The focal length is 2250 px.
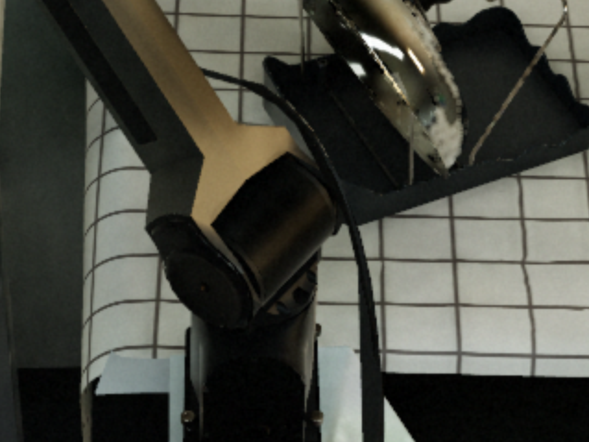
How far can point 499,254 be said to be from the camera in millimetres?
1466

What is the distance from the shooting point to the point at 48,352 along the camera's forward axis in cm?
230.4

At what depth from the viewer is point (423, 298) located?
1.437 meters

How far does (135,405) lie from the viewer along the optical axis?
2332mm

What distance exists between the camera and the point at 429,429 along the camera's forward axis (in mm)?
2322

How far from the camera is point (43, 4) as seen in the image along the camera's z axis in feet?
4.000

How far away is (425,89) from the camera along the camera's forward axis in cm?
137.0

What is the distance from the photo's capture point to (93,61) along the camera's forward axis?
1223 millimetres

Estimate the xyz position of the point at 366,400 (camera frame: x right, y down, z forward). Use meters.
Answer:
(0.040, 0.099, 1.249)

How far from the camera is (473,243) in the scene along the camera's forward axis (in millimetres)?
1473
